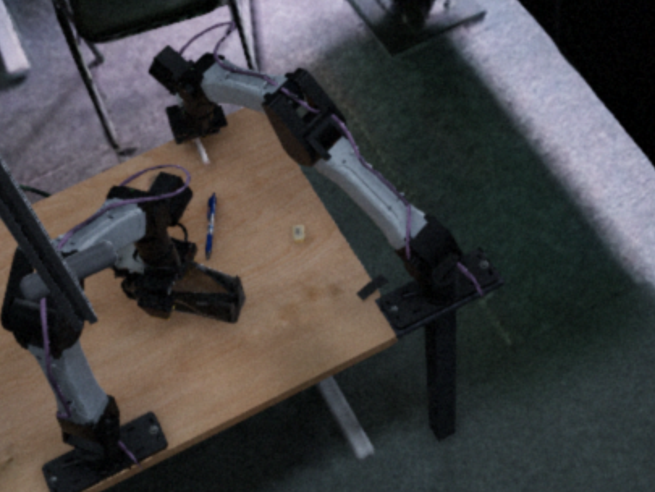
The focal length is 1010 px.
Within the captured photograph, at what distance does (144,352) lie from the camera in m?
1.72

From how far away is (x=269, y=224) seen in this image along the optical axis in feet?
6.03

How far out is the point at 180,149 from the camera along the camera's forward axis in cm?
195.8

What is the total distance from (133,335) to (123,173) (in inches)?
14.23

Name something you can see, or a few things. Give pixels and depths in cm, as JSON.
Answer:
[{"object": "black mesh pencil case", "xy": [202, 300], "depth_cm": 163.8}]

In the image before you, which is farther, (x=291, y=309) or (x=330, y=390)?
(x=330, y=390)

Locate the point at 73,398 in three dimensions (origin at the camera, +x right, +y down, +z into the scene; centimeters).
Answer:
(-36.5, 22.0, 143.6)

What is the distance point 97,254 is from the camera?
90.0 centimetres

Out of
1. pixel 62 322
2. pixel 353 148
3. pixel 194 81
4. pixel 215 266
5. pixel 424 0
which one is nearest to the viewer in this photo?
pixel 62 322

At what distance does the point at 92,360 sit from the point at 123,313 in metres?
0.10

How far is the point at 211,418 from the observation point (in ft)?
5.38

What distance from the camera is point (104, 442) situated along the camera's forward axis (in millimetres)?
1519

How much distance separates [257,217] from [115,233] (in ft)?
1.54

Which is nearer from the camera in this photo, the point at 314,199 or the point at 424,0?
the point at 314,199

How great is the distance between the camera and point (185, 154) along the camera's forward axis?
195.0cm

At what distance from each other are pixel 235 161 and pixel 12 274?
69.0 centimetres

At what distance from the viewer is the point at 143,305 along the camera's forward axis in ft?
5.39

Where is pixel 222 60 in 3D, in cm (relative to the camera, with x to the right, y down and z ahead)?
(-17.7, -31.2, 169.1)
